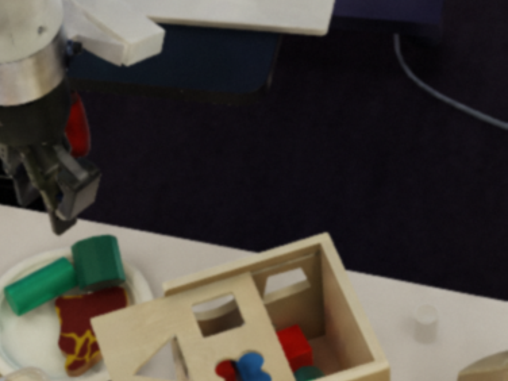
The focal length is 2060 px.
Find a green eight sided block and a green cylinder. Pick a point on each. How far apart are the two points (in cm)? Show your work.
Green eight sided block: at (108, 265), depth ≈ 175.5 cm
Green cylinder: at (27, 300), depth ≈ 176.5 cm
Difference across the image ≈ 7.5 cm
Depth difference = 176.5 - 175.5 = 1.0 cm
Distance = √(difference across the image² + depth difference²) = √(7.5² + 1.0²) = 7.6 cm
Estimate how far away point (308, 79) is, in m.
2.893
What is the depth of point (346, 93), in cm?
286.9
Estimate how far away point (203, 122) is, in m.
2.874
